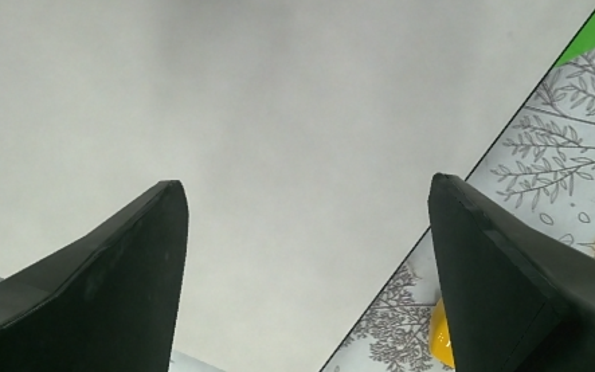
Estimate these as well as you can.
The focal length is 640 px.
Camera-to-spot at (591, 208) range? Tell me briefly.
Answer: Approximately 26.8 cm.
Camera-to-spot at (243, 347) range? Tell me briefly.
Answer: Approximately 30.5 cm.
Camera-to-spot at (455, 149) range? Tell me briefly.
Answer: Approximately 25.1 cm.
